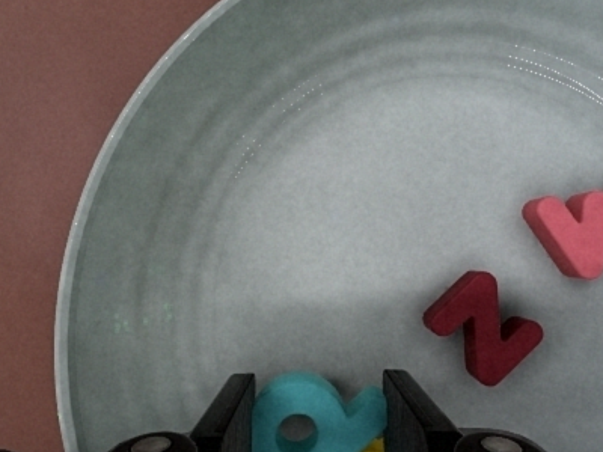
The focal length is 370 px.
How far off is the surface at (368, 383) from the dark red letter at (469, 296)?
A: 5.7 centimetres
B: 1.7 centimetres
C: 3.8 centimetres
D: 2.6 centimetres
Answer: C
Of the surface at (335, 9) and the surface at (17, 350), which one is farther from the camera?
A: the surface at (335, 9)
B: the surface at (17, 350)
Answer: B
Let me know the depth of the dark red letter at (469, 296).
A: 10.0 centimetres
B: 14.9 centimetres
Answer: A
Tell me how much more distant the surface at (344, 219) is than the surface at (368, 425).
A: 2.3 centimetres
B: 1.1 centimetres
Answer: A
